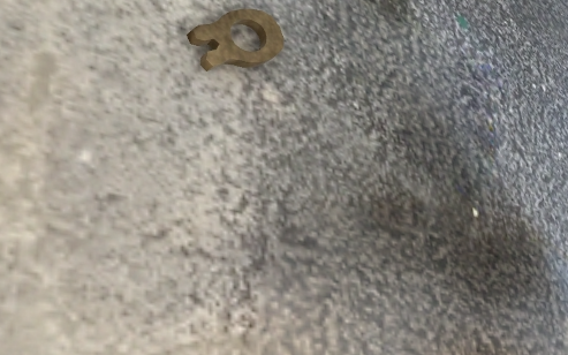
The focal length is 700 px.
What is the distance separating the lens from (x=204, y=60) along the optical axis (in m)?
0.291

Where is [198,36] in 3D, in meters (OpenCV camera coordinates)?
(-0.036, -0.059, 0.291)

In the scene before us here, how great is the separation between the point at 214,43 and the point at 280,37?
39mm

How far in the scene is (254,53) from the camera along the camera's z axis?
0.309 meters

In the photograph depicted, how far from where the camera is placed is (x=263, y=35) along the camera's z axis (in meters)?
0.320

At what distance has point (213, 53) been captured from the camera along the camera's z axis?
0.963ft

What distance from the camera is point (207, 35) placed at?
295mm

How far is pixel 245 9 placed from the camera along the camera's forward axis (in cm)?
31.5

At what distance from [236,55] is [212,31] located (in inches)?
0.58

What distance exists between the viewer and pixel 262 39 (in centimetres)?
32.1

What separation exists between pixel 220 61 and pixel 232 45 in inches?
0.47

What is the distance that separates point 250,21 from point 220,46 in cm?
2.7

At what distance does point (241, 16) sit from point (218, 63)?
0.032 m

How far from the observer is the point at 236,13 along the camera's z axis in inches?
12.23

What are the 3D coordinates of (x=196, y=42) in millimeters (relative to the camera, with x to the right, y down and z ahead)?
(-37, -57, 293)

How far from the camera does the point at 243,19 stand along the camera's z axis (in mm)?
313

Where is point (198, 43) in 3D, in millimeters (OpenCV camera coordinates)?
(-36, -57, 294)
